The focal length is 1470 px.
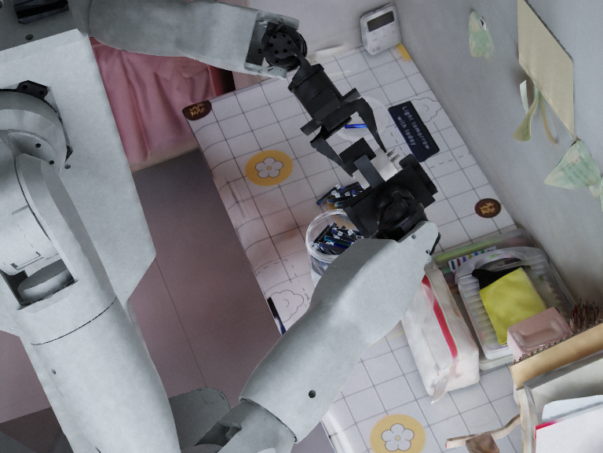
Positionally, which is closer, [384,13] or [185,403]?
[384,13]

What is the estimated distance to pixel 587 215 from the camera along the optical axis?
2.030 m

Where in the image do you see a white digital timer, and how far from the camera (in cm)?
(376, 33), 264.6 cm

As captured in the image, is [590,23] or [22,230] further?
[590,23]

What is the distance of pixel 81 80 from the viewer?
1735 millimetres

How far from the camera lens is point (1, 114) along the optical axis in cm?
169.0

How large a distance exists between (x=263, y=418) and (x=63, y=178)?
390 millimetres

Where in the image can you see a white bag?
[436,327]

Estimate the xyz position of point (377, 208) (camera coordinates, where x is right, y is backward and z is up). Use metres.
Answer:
(0.105, -2.025, 0.024)

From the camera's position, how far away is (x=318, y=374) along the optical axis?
182.1 cm

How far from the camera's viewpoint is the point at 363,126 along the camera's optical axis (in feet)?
8.355

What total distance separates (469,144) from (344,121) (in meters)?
0.343

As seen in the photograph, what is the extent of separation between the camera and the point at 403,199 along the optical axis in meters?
1.987

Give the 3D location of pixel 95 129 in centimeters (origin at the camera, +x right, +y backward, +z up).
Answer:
(-25.3, -179.9, 11.9)

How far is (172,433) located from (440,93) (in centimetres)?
101.5

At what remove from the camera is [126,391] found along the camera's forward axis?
169.1 centimetres

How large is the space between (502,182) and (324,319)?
0.629m

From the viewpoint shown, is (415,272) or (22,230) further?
(415,272)

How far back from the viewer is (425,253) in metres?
1.902
